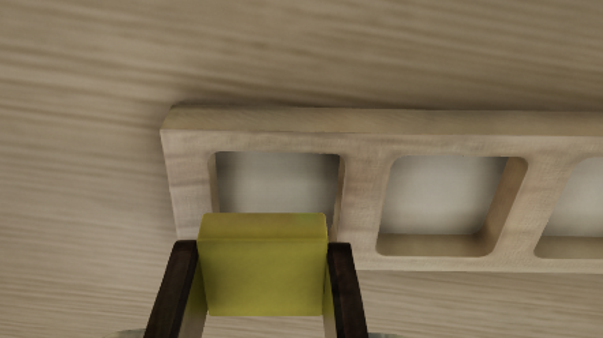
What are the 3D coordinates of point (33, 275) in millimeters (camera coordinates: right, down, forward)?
(-105, 42, 167)

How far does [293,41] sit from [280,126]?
2.3cm

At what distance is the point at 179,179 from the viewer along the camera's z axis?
4.84 inches

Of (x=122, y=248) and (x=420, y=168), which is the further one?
(x=122, y=248)

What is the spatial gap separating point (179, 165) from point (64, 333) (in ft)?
0.402

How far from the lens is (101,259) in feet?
0.534

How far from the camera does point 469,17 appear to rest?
0.113 m

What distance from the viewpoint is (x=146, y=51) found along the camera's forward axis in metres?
0.116

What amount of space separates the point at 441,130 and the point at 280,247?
0.175ft

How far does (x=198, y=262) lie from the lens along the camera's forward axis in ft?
0.349

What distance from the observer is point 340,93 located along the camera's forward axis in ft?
0.409

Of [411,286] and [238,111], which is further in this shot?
[411,286]

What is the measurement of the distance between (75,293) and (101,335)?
0.095 feet

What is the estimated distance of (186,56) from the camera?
0.117 metres

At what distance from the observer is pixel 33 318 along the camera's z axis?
0.183 metres

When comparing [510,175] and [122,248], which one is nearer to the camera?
[510,175]

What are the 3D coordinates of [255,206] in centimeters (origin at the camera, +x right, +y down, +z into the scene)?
(-1.5, 1.2, 14.3)
